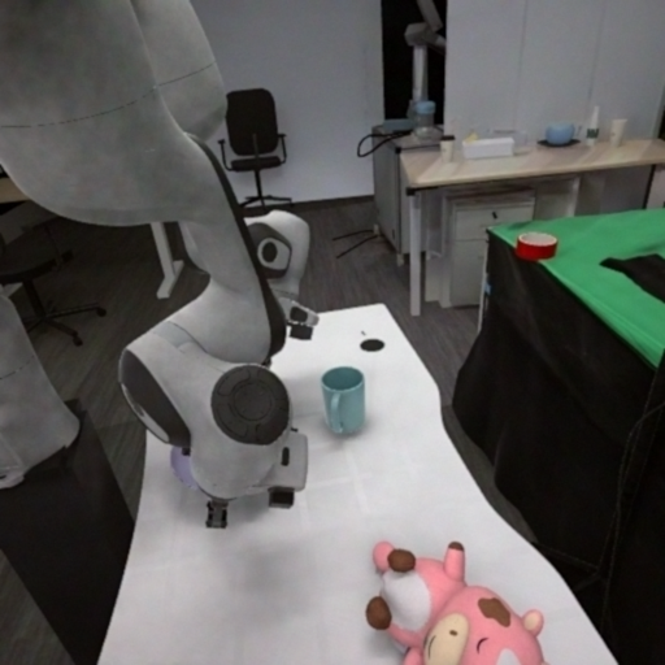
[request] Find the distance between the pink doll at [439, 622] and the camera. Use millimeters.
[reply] 474 mm.
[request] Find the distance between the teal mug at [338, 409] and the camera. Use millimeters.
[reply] 801 mm.
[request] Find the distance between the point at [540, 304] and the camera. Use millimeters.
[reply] 1193 mm.
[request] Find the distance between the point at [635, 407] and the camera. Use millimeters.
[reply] 914 mm.
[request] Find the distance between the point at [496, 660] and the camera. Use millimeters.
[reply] 438 mm.
